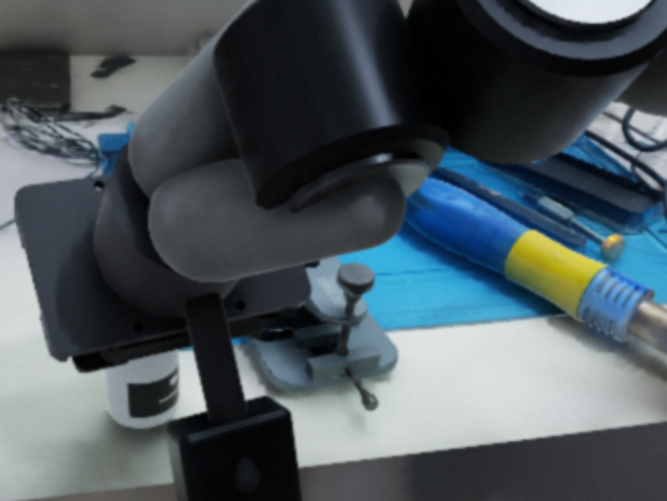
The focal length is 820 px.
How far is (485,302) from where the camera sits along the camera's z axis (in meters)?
0.533

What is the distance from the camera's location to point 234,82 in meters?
0.228

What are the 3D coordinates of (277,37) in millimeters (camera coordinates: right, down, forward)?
(-15, -55, 219)

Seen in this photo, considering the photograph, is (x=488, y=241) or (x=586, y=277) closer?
(x=586, y=277)

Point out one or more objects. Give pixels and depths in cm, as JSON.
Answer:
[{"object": "grey clamp holder", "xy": [371, 348], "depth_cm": 45.1}]

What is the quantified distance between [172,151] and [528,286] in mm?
337

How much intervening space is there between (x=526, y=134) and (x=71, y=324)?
168 mm

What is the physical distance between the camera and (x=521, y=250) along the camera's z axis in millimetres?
531

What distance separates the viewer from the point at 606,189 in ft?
2.277

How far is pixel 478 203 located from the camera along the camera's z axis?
1.845ft

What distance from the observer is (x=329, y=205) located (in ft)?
0.741

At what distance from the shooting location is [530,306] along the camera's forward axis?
53.5 centimetres

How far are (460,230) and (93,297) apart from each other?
31.4 cm

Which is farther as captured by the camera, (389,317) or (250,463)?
(389,317)

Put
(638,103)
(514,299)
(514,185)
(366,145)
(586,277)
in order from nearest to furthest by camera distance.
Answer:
(366,145), (638,103), (586,277), (514,299), (514,185)

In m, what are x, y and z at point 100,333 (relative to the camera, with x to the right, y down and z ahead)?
(-0.083, 0.030, 0.291)

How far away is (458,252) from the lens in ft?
1.863

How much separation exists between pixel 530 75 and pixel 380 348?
28.5cm
